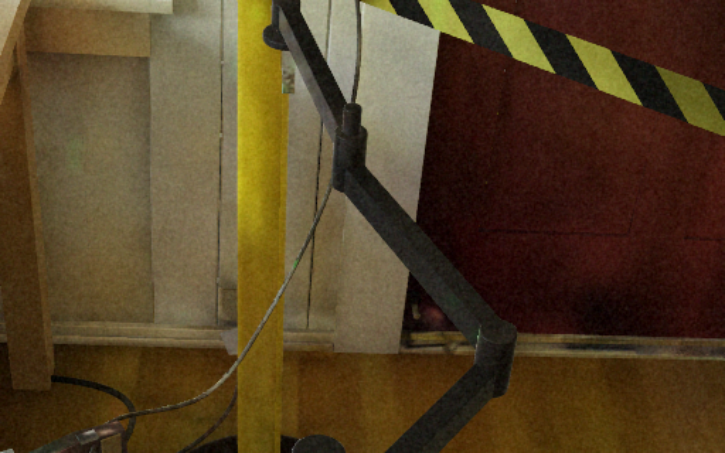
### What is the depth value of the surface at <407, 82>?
2.09 m.

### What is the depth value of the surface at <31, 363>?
2.26 m.

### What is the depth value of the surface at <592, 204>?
2.30 m.

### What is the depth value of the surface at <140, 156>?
2.18 m.

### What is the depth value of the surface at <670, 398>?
2.39 m.

